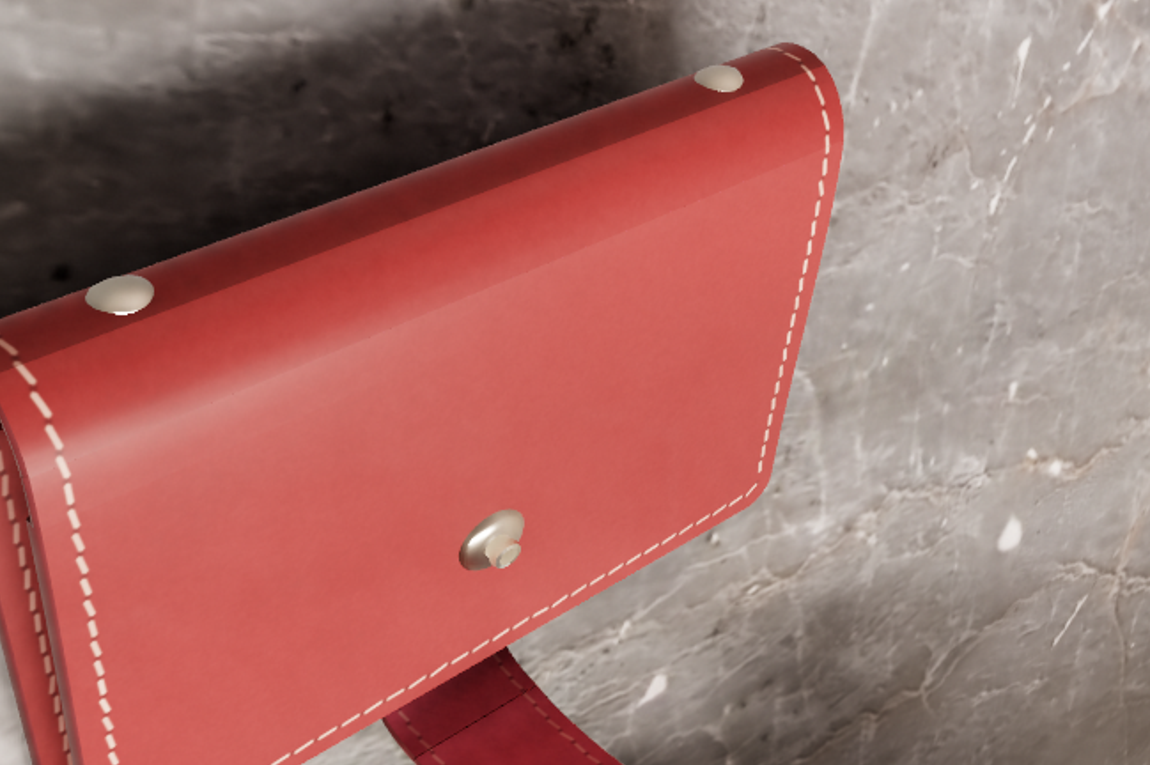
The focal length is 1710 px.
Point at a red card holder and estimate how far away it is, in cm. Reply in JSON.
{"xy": [309, 567], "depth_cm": 18.9}
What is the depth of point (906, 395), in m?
0.30
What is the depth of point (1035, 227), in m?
0.32
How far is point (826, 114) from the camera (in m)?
0.21
